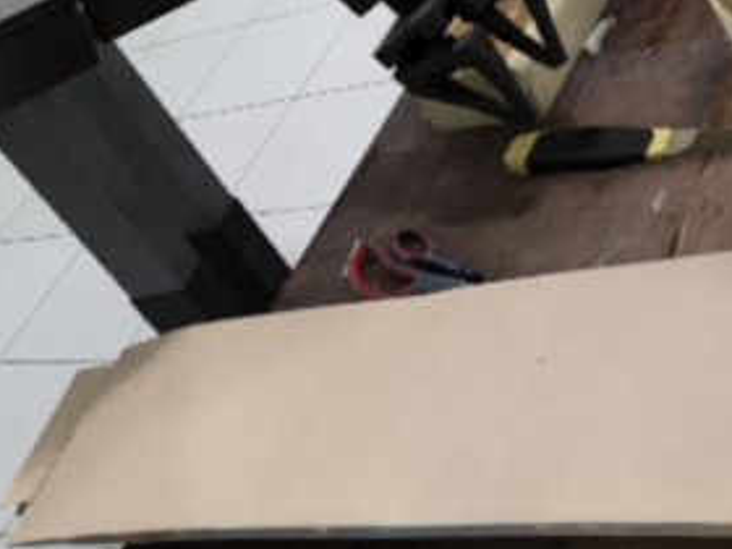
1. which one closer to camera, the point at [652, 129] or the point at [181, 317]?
The point at [652, 129].
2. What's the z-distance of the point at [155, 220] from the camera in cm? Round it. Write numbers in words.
One hundred twenty-seven centimetres.
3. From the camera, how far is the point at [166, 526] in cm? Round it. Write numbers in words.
Seventy centimetres.
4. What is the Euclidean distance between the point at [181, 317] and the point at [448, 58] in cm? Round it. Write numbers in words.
Sixty-six centimetres.
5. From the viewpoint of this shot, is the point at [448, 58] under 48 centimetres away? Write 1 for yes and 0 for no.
0
